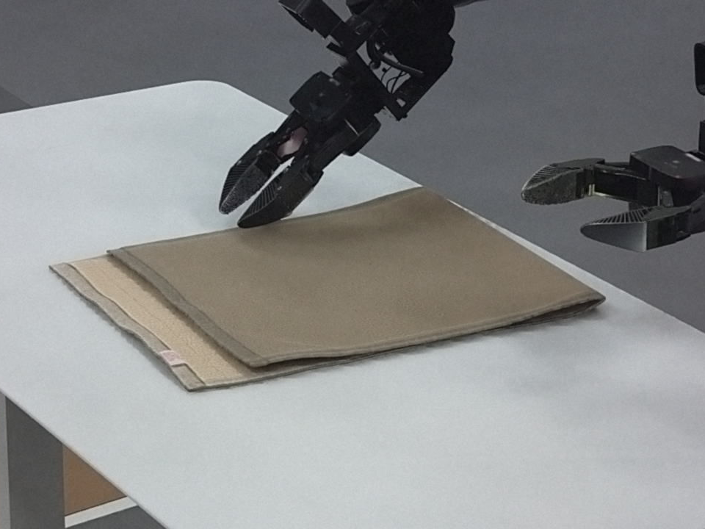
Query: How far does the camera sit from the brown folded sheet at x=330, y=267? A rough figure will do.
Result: The depth is 2.5 metres.
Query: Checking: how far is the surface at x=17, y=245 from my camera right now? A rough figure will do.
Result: Approximately 2.5 metres.
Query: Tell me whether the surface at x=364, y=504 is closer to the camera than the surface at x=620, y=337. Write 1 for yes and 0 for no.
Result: 1
